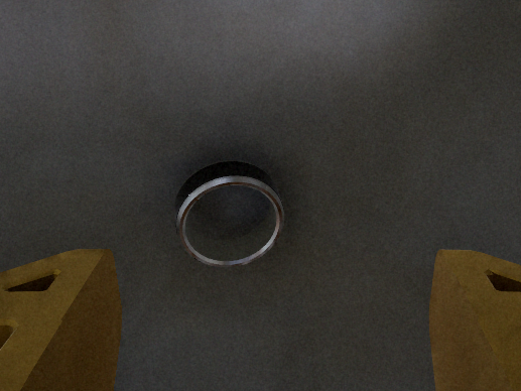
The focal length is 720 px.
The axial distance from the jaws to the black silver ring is 1.5in.
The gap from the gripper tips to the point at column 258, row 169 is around 1.8in.
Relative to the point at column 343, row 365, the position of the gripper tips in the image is higher.
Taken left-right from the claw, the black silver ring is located 0.5in left.
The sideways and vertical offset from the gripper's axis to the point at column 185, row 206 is 0.7in left and 0.7in down.
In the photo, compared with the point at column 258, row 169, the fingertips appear lower.
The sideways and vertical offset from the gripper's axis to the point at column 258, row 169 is 0.2in left and 0.6in down.
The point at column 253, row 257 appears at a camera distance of 5.6in.
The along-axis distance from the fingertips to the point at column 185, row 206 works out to 1.4in.
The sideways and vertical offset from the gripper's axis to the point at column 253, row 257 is 0.2in left and 1.3in down.
